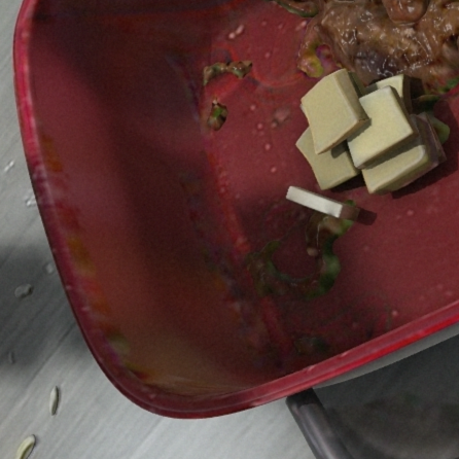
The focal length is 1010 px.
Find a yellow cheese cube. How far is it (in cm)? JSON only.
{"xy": [342, 111], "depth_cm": 45.0}
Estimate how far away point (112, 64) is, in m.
0.516
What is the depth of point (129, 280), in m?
0.437
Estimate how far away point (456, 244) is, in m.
0.431
